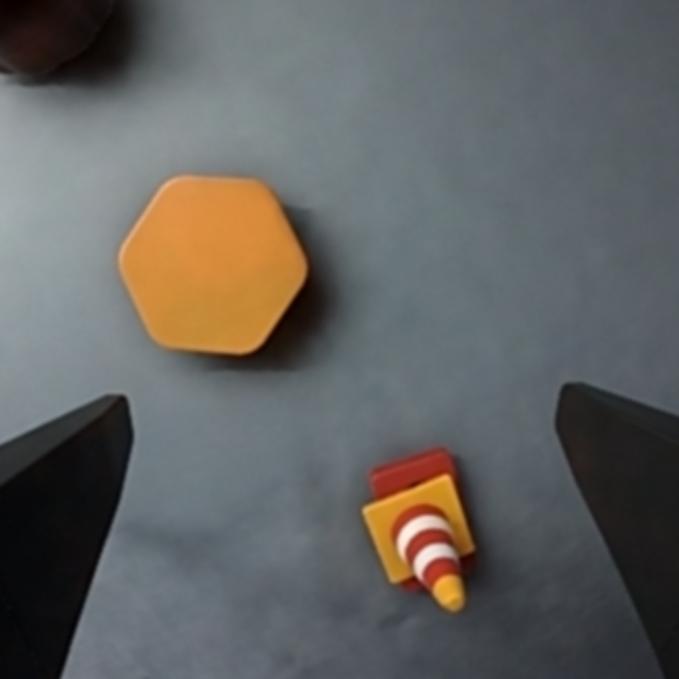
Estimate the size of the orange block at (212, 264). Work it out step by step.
True size ≈ 5.1 cm
Edges: (119, 260), (307, 270)
Size in the image = √((307 - 119)² + (270 - 260)²) = 188 px
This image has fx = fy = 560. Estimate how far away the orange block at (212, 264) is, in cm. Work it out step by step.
Depth = focal length × true size / size in the image = 560 × 5.1 / 188 = 15.2 cm
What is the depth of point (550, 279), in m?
0.16
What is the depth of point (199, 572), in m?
0.17
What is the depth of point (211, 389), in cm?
16.4
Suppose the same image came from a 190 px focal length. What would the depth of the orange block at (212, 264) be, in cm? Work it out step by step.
Depth = focal length × true size / size in the image = 190 × 5.1 / 188 = 5.2 cm
